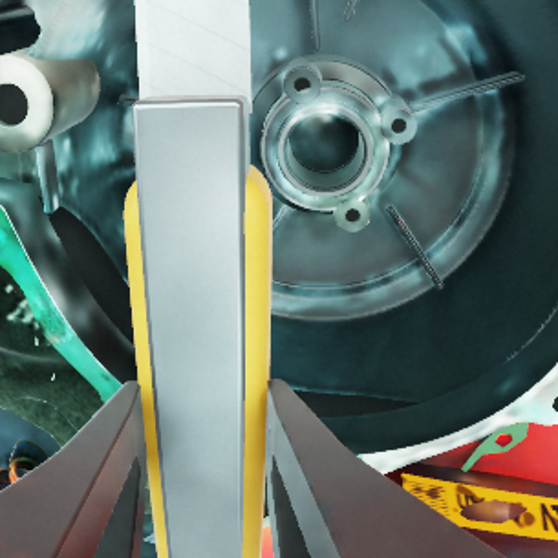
Prompt: Depth ordering question: the flat scraper at (x=187, y=379) in front of pixel (x=533, y=412) relative to the camera? Write 1 for yes and 0 for no.
Response: 1

Prompt: How far away from the viewer does pixel (x=291, y=547) sit? Reply in plain English.
Response: About 9.3 centimetres.

Prompt: How far is the flat scraper at (x=187, y=379) from pixel (x=533, y=412)? Reply in plain English.
Response: Around 9.1 centimetres.

Prompt: Depth to pixel (x=169, y=152), please. Reply in plain English.
Response: I'd estimate 8.6 centimetres.

Prompt: Give the range difference of pixel (x=441, y=246) relative to pixel (x=253, y=174). Reply in plain English.
Response: Pixel (x=441, y=246) is 9.6 centimetres farther back.

